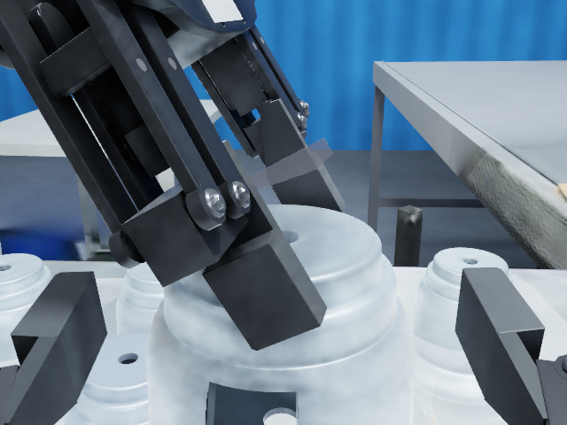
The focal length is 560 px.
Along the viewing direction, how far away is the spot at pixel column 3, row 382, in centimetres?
8.0
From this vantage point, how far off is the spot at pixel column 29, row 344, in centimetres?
9.1
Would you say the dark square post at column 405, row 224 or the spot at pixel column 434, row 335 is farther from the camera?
dark square post at column 405, row 224
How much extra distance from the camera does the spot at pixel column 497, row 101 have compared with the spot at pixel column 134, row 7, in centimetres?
130.7
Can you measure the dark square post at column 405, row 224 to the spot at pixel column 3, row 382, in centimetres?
109.4
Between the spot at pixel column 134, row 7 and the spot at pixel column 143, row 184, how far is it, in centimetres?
2.9
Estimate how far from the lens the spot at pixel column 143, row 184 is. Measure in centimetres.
9.9
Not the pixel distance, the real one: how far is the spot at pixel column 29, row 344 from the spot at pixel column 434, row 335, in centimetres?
32.8
